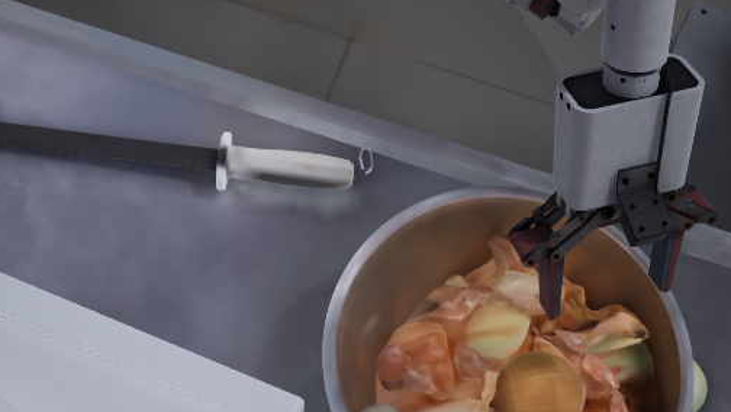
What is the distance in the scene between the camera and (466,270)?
1.094 metres

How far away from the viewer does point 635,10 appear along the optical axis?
2.163 feet

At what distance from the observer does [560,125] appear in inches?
28.62

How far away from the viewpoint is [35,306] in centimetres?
81.2

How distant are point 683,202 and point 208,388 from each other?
349 mm

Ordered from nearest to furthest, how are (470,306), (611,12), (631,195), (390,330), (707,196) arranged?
(611,12) < (631,195) < (470,306) < (390,330) < (707,196)

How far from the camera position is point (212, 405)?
79.0 cm

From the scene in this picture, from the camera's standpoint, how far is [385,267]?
1.035 metres

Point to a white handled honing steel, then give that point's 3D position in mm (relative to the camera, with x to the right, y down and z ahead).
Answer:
(177,154), at (-185, -51, 1132)

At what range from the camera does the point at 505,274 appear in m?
1.061

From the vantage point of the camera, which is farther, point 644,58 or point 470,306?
point 470,306

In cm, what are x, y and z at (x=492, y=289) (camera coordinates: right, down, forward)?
(11.2, 7.4, 101.4)

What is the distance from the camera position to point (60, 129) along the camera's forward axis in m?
1.145

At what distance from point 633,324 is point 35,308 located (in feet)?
1.686

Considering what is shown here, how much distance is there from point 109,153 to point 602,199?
566 mm

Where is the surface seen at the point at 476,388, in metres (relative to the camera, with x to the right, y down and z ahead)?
(0.092, 0.151, 0.953)

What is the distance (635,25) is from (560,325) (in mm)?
454

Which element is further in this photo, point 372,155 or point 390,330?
point 372,155
